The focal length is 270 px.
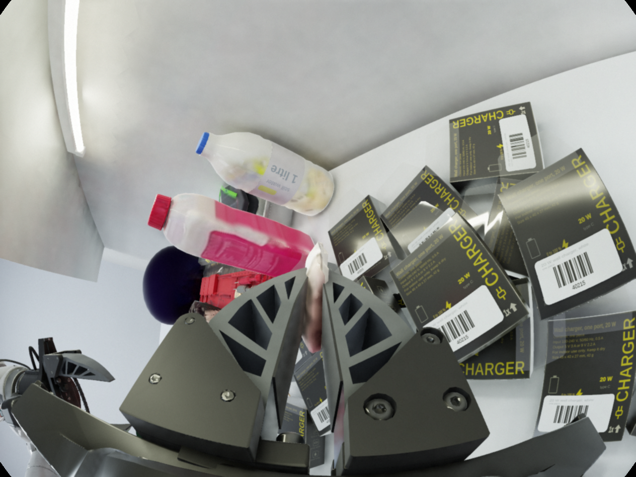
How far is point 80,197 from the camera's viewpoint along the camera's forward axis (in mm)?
534

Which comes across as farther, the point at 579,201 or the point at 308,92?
the point at 308,92

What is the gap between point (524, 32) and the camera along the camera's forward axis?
0.463 feet

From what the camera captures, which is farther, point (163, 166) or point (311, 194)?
point (163, 166)

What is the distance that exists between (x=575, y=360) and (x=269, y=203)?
44.3cm

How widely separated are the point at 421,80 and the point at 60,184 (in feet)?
2.11

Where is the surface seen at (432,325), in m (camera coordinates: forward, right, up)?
(0.170, 0.080, -0.061)

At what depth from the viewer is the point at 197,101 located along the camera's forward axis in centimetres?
28.6

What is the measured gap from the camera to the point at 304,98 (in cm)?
28.4

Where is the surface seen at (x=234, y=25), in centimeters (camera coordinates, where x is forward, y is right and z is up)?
(18.7, -7.9, 20.0)

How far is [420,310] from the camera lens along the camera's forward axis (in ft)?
0.59

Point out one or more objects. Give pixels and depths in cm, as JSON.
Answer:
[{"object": "black box", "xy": [546, 203], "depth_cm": 12.5}, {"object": "pink bottle", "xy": [284, 247], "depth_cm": 34.4}, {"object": "translucent bottle", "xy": [306, 194], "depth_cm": 37.5}, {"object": "tissue", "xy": [312, 317], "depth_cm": 9.7}]

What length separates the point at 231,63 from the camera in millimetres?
232

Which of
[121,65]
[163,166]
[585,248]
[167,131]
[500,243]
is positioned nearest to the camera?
[585,248]

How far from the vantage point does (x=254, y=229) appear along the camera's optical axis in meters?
0.33

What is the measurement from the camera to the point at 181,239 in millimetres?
283

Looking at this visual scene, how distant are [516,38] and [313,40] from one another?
0.20m

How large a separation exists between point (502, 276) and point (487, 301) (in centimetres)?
1.9
